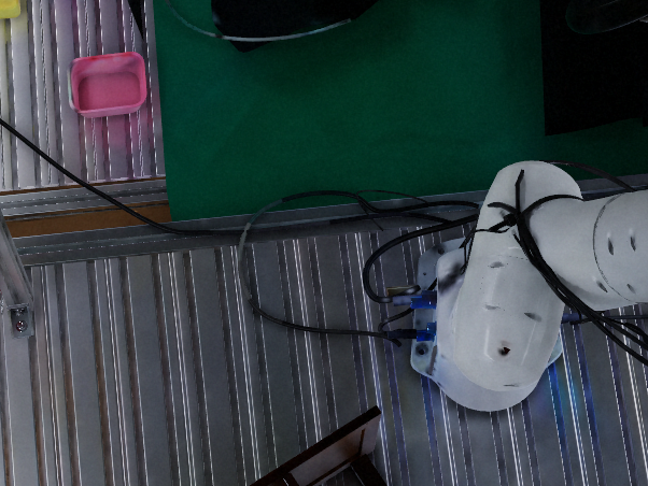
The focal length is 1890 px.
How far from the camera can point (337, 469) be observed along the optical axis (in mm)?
2282

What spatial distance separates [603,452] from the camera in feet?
7.62

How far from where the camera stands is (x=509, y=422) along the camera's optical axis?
2332mm

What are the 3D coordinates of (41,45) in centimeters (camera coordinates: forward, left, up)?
(252.2, 37.7, 26.4)

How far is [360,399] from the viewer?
2.35m

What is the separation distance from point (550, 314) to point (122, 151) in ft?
2.42

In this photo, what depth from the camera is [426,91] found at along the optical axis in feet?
8.23

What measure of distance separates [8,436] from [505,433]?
61.3cm

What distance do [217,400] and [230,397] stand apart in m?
0.02

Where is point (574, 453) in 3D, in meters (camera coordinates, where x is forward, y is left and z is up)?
(2.322, -0.308, -0.259)

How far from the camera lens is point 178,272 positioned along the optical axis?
2.38 meters

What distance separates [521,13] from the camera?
2.55 metres

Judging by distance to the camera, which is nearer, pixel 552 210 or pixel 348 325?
pixel 552 210

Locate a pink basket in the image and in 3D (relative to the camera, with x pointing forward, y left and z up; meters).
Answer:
(92,91), at (2.498, 0.307, 0.200)

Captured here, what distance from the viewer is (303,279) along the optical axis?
238.4 centimetres

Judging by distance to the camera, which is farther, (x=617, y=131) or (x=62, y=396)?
(x=617, y=131)

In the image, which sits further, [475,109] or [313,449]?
[475,109]

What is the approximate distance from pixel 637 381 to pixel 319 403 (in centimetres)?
39.8
